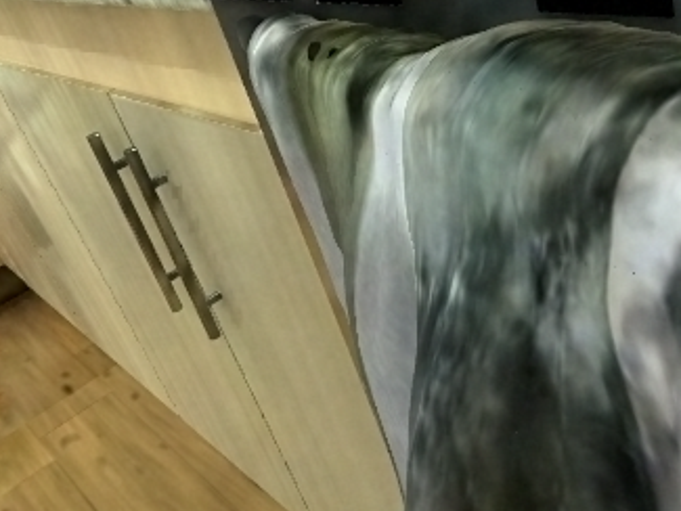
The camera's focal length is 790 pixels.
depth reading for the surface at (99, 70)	72.6 cm
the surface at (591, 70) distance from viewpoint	12.4 cm
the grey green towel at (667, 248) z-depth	10.8 cm
